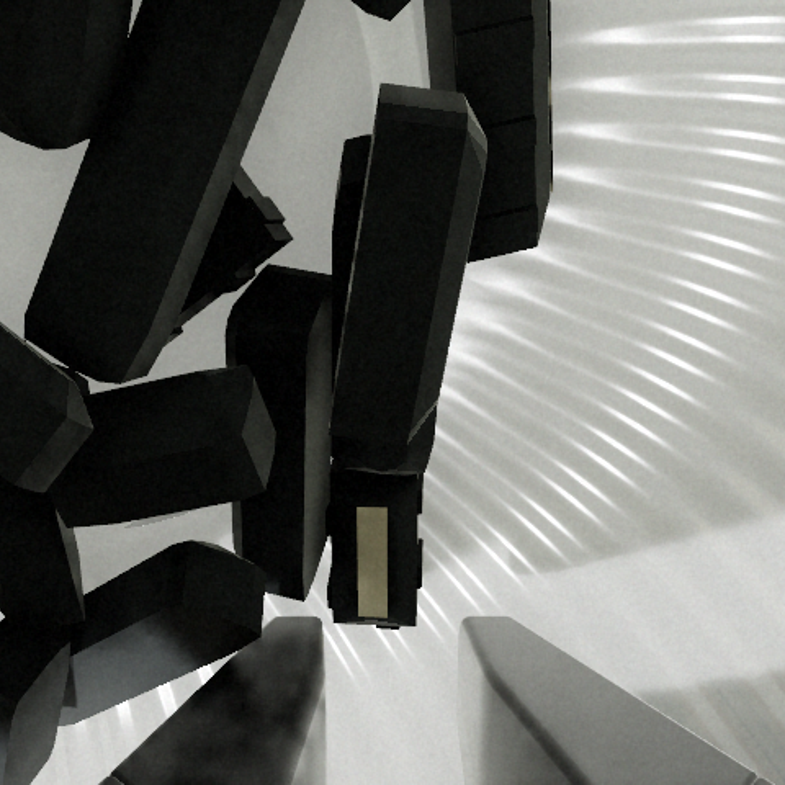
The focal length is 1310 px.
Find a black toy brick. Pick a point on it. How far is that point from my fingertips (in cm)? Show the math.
Where the fingertips would meet: pixel (391, 676), depth ≈ 11.1 cm
Black toy brick: pixel (172, 131), depth ≈ 7.7 cm
Ahead = object depth - fingertip depth = 7.7 - 11.1 = -3.4 cm
Right of the fingertips ≈ -1.7 cm
Down from the fingertips ≈ -3.9 cm
Total distance = sqrt(ahead^2 + right^2 + down^2) = sqrt((-3.4)^2 + (-1.7)^2 + (-3.9)^2) = 5.4 cm
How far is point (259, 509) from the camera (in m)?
0.101
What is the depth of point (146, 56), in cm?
7.7
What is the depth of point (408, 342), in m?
0.080
